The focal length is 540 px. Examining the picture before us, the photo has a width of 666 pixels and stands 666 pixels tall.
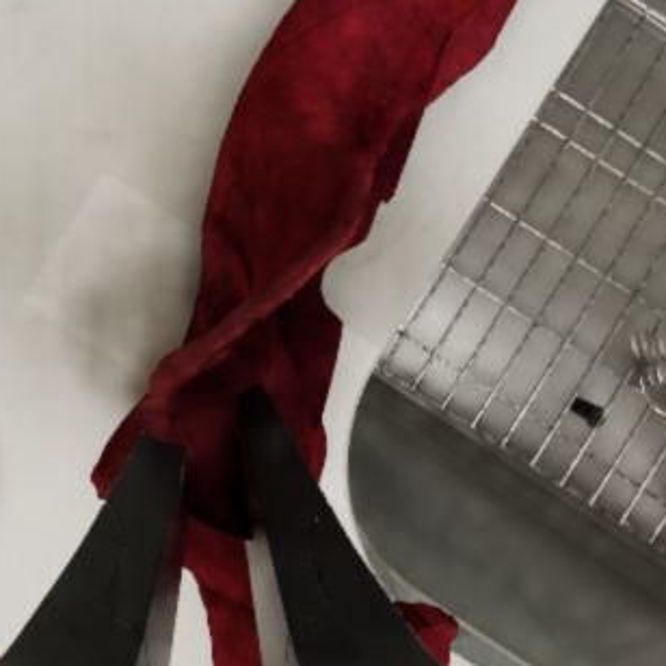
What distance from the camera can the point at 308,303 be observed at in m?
0.17

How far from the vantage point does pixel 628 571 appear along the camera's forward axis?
1.874 ft

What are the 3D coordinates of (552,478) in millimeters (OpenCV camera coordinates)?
(149, 84, 514)

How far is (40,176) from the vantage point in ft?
0.54

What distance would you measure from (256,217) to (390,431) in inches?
12.10

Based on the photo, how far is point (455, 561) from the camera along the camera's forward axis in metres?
0.33

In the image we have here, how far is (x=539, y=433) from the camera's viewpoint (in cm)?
53.5

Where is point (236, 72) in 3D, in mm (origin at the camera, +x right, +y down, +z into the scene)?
(-34, -93, 169)

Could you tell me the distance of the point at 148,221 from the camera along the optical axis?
0.18 metres

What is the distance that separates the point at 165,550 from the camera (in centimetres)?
9.0

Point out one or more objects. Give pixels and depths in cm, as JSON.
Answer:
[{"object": "fork", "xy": [660, 401], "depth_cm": 50.3}, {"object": "red cloth", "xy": [370, 29], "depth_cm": 13.5}]

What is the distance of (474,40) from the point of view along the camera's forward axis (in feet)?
0.56
